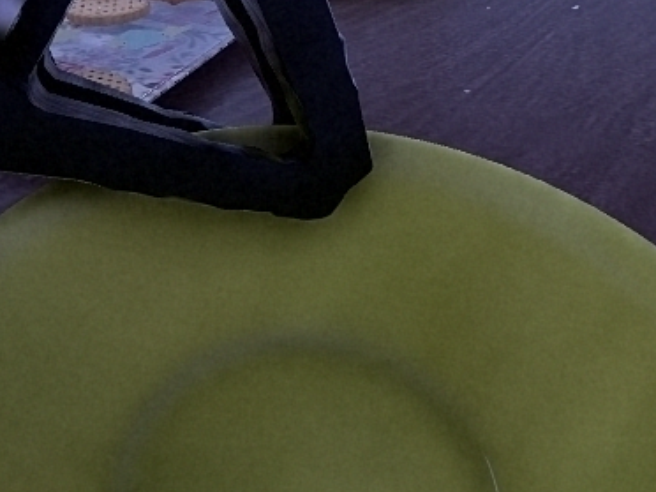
| Euclidean distance pixel column 228, row 233 to the round cookie at column 110, row 13 | 23.5 cm |
| closer to camera (pixel column 487, row 230 vs the round cookie at column 110, row 13) | Pixel column 487, row 230 |
| line length pixel column 342, row 62 to pixel column 596, row 175 | 15.7 cm |
| estimated depth of pixel column 228, row 233 | 11.5 cm |
